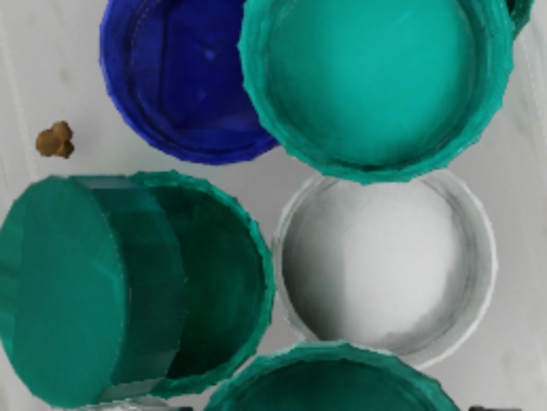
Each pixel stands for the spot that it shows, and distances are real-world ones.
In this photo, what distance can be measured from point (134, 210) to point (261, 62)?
3.1 cm

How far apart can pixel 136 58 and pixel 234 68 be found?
1.9 centimetres

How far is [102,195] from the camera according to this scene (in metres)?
0.13

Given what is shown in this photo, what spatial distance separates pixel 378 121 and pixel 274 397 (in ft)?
0.15

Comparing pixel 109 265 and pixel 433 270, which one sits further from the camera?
pixel 433 270

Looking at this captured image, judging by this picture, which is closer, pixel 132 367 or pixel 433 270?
pixel 132 367

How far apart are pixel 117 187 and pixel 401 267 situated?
5.5cm

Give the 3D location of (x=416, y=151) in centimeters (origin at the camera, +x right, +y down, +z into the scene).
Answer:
(2.3, -0.9, 12.9)

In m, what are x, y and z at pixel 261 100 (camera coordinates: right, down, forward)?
(-0.002, -0.016, 0.122)

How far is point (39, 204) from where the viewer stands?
13.8 cm

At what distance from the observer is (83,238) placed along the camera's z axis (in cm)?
13.0

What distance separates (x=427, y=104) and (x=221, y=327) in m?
0.06

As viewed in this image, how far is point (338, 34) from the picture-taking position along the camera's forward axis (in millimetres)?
131

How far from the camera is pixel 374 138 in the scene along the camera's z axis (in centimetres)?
13.0

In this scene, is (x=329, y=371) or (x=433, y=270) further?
(x=433, y=270)

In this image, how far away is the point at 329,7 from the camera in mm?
131

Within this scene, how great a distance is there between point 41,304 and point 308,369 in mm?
52

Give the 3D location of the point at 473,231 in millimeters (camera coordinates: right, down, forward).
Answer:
(38, 5, 151)

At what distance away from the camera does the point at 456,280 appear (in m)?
0.15

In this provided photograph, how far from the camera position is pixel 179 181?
0.14 metres

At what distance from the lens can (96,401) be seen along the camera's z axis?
0.13m
